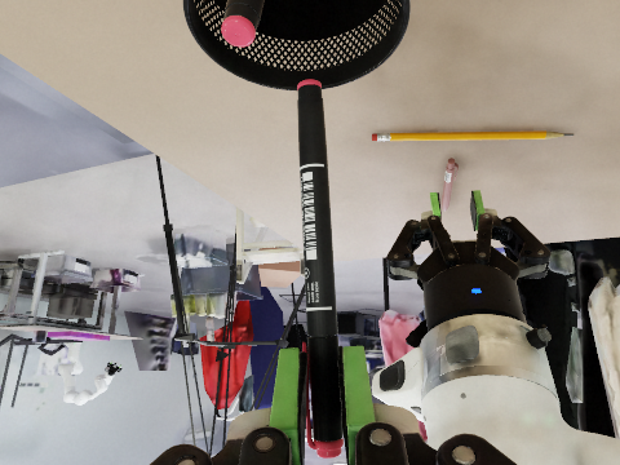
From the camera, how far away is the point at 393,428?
4.60 inches

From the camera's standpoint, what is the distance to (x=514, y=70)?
348 mm

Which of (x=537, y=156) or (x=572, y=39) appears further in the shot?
(x=537, y=156)

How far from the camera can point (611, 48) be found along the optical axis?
32.4 cm

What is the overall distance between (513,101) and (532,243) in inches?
4.77

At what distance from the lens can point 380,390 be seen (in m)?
0.370

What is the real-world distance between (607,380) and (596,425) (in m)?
0.190

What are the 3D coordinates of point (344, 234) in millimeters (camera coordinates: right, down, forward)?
(54, 3, 730)

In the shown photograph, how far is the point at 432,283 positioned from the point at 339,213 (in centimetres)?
27.9

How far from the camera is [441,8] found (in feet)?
0.959

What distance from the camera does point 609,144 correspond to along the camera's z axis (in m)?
0.449

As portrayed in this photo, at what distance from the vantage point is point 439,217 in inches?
17.91

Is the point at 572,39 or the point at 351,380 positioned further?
the point at 572,39

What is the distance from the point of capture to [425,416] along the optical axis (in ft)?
1.022

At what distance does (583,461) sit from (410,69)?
0.277 meters

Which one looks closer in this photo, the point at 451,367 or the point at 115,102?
the point at 451,367

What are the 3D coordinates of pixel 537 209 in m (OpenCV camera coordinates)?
(0.300, -0.030, 0.616)
